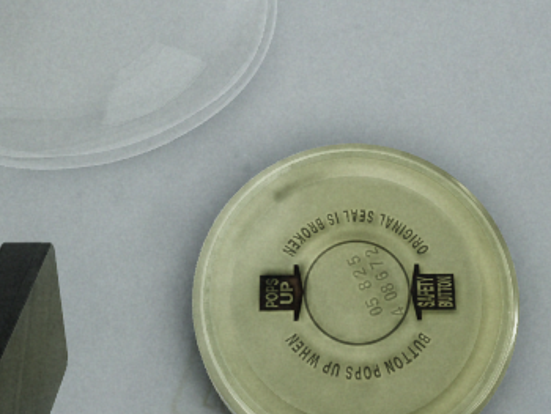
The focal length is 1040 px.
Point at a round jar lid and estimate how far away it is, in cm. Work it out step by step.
Position in the image: (373, 343)
Opposite edges: (192, 292), (519, 292)
Span in pixels = 519 - 192 = 327 px
True span ≈ 6.6 cm
Distance from the camera = focal length * true span / span in pixels = 1040 * 6.6 / 327 = 21.0 cm
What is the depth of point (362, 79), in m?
0.241
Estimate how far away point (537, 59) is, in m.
0.244
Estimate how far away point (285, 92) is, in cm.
24.0
